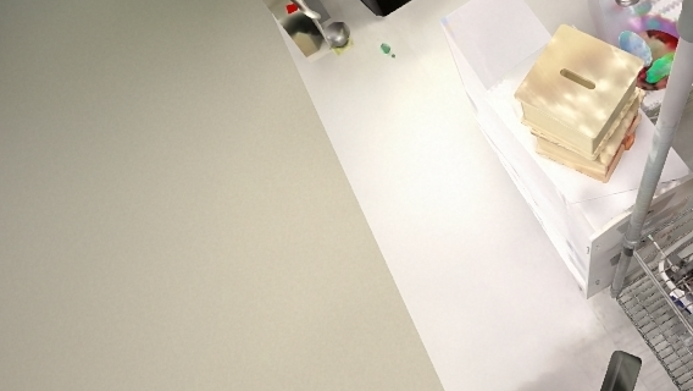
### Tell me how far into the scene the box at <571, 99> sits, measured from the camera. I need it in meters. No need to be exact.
1.1m.

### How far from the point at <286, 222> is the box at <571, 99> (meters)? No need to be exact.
1.5m.

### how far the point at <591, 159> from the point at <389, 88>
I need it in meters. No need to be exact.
1.4m.

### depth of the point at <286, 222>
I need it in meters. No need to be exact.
2.4m.

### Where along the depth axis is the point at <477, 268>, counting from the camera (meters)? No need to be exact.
2.1m.

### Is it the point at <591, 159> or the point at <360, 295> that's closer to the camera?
The point at <591, 159>.

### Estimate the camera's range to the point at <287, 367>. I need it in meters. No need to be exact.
2.2m.

